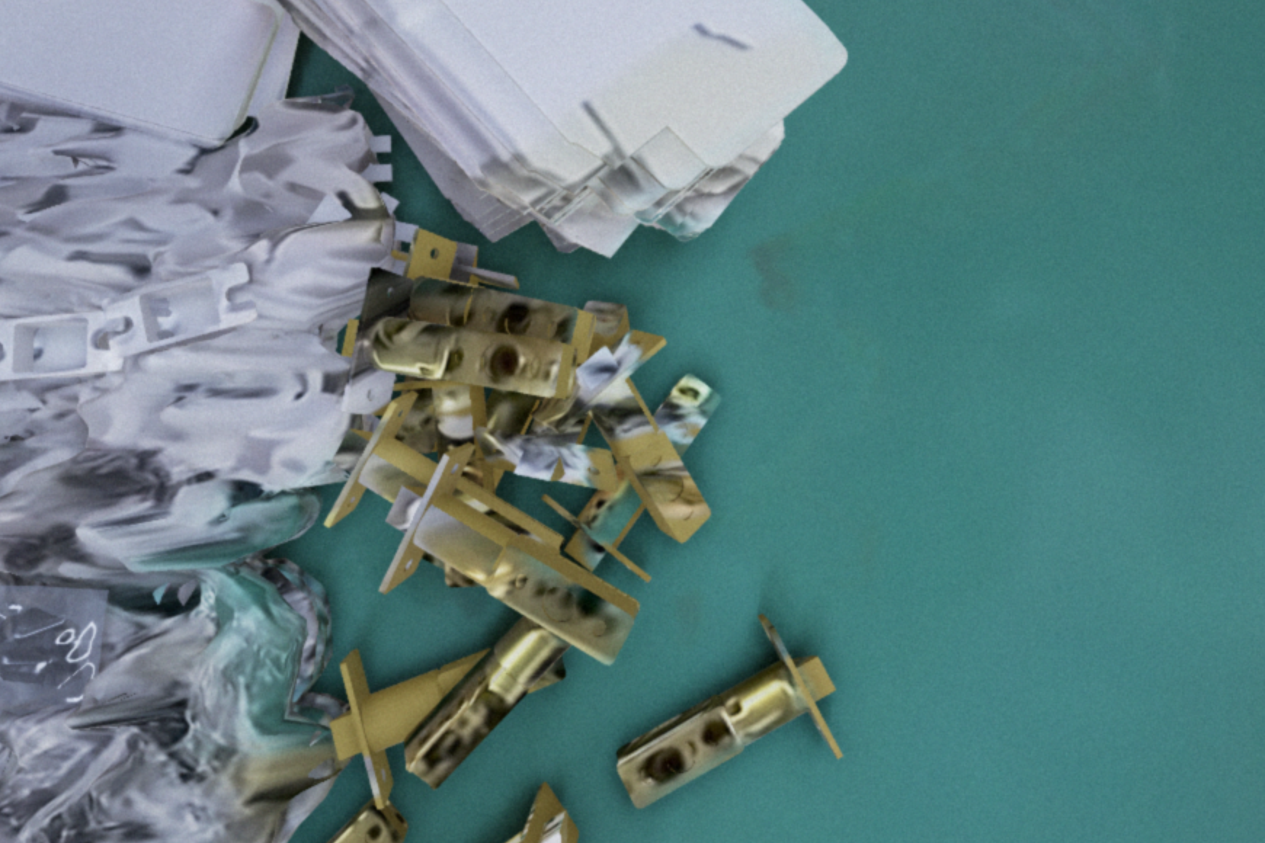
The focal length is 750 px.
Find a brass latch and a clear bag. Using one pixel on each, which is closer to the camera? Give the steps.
Brass latch: at (807, 683), depth ≈ 31.3 cm
Clear bag: at (234, 635), depth ≈ 28.4 cm
Comparison: 28.4 < 31.3
Closer: clear bag
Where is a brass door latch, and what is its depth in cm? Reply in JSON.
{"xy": [605, 621], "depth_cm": 25.6}
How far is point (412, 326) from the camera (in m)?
0.283
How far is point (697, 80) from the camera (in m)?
0.263
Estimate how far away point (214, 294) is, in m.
0.311
